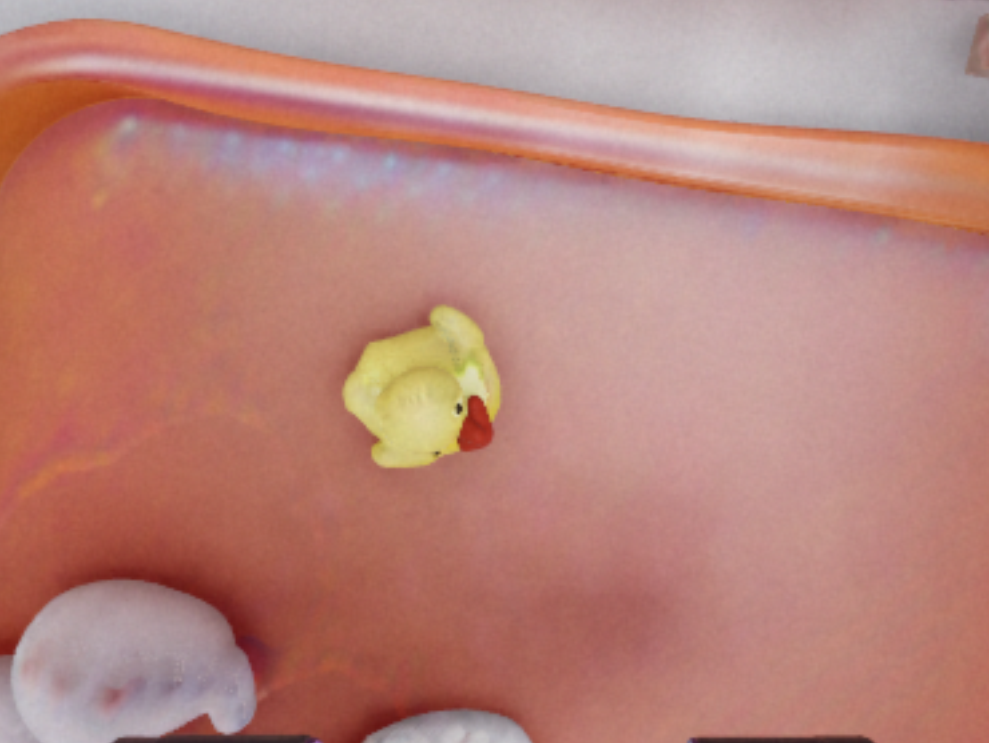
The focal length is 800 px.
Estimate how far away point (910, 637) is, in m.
0.186
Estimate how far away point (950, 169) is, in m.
0.161
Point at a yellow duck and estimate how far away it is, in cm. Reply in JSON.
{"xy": [418, 386], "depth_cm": 14.9}
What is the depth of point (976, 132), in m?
0.180
